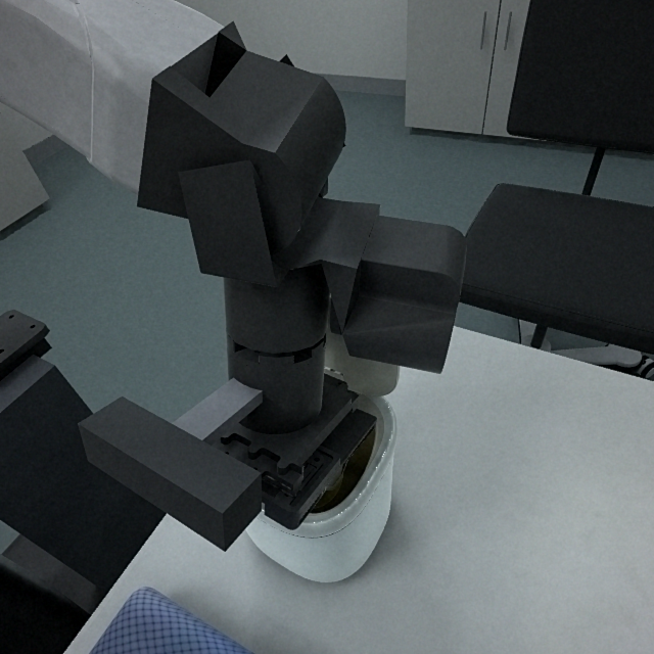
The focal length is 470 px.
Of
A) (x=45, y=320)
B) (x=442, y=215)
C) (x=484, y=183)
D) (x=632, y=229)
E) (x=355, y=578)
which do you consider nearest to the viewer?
(x=355, y=578)

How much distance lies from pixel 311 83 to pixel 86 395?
4.903ft

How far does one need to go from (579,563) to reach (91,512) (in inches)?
22.63

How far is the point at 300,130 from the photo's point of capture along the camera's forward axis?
17.6 cm

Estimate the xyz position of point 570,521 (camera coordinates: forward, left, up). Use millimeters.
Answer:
(406, -209, -167)

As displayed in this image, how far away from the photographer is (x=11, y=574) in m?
0.64

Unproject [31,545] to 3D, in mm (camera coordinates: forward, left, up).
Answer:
(941, 589, -434)

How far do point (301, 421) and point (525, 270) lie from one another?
0.82 metres

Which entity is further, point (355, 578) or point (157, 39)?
point (355, 578)

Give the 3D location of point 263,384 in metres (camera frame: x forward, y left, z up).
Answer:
(0.253, 0.034, -0.031)

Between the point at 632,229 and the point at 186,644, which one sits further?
the point at 632,229

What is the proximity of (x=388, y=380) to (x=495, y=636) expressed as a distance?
21.4cm

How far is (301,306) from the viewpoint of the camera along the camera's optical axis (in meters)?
0.23

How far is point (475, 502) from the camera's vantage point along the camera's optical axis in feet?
1.40

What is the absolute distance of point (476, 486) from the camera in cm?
43.5

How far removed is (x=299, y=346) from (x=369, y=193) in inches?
78.13

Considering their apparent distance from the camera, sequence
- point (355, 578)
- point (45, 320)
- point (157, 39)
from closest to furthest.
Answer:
point (157, 39)
point (355, 578)
point (45, 320)

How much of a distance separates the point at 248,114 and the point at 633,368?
1.37 meters

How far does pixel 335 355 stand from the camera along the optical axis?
33.6 cm

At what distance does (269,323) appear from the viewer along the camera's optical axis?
0.767ft

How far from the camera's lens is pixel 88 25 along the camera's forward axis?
158mm

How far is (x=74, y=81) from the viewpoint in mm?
168

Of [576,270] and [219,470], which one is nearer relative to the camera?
[219,470]
